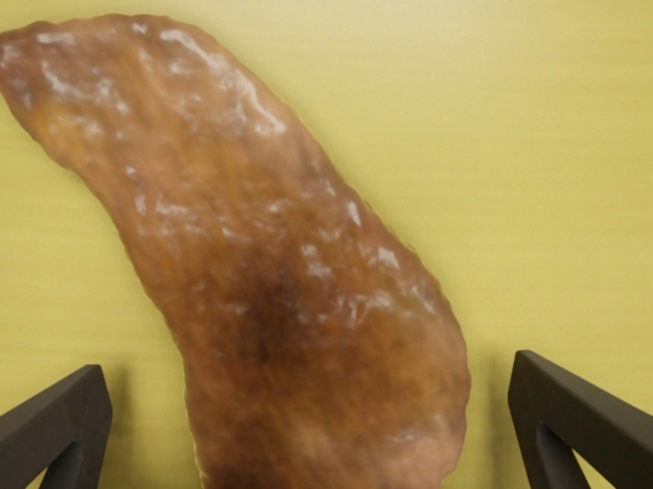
How long is a straight line from the fingertips to pixel (x=406, y=74)?
A: 31 millimeters
B: 7 millimeters
C: 67 millimeters
D: 15 millimeters
C

How long is a straight line from the fingertips to the steak at pixel (x=201, y=209)?
A: 42 millimeters
B: 9 millimeters
C: 25 millimeters
D: 15 millimeters
A

How long is a straight line from the fingertips to pixel (x=602, y=330)?
A: 117 millimeters
B: 73 millimeters
C: 188 millimeters
D: 303 millimeters
B

